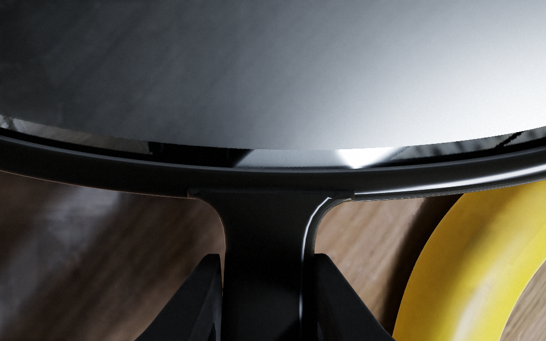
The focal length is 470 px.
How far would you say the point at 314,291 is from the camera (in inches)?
4.04

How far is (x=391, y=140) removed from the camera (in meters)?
0.10

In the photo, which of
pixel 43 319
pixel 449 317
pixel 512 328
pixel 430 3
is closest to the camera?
pixel 430 3

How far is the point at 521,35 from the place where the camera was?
9.8 centimetres

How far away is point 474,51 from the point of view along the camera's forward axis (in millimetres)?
99

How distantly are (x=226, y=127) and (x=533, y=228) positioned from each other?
122 mm

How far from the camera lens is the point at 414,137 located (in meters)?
0.10

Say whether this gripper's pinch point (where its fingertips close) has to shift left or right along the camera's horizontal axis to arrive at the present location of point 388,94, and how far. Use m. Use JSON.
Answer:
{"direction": "right", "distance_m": 0.026}

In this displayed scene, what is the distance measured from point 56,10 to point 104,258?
7.0 cm

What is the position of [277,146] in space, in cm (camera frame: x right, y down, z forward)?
(0.1, -0.5, 10.1)

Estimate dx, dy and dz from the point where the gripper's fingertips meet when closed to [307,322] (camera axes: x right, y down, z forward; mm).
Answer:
(9, 10, -6)

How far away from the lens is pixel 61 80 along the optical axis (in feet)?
0.32

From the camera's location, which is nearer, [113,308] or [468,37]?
[468,37]

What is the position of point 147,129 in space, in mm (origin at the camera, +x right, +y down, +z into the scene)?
(-27, -9, 100)

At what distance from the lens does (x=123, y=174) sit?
9.8 centimetres

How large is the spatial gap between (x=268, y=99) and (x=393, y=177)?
31mm

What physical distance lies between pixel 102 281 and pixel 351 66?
92 millimetres

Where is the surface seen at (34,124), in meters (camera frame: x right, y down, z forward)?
(-0.050, -0.010, 0.099)

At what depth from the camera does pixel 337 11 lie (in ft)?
0.32

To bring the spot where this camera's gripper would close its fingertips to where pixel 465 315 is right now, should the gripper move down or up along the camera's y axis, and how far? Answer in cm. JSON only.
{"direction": "down", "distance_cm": 2.6}

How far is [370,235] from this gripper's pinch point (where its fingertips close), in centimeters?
7.9

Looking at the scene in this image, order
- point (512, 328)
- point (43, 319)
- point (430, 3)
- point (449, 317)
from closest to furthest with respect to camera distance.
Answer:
point (430, 3) < point (43, 319) < point (449, 317) < point (512, 328)

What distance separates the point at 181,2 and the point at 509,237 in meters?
0.13

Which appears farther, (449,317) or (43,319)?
(449,317)

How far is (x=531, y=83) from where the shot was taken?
0.329 ft

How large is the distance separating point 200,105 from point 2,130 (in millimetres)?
42

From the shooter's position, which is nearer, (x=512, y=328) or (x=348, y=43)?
(x=348, y=43)
